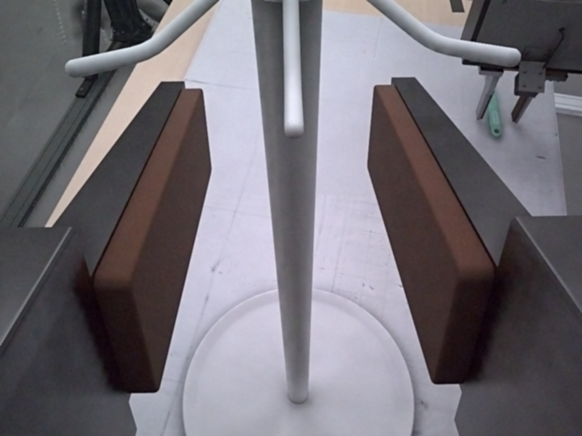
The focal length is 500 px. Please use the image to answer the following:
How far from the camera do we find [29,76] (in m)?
1.624

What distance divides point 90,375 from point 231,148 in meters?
0.596

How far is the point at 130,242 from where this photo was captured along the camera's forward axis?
4.5 cm

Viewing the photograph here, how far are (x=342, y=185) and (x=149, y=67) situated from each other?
1.174 feet

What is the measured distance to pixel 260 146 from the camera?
627mm

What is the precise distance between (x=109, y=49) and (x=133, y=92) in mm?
1094

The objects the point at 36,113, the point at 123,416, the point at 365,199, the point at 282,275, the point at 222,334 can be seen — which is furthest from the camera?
the point at 36,113

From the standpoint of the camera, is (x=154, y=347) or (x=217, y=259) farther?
(x=217, y=259)

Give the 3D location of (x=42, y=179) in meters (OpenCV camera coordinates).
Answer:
(-0.675, -0.106, 1.363)

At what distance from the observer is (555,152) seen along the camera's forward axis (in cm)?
61.9

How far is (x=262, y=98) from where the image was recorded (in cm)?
15.0

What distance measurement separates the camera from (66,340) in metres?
0.036

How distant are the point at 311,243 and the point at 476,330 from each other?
0.578 ft

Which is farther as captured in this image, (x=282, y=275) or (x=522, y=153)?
(x=522, y=153)

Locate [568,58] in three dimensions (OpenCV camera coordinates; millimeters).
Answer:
(294, -169, 530)

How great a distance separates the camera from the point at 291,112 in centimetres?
8.6

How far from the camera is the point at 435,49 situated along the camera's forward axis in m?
0.103
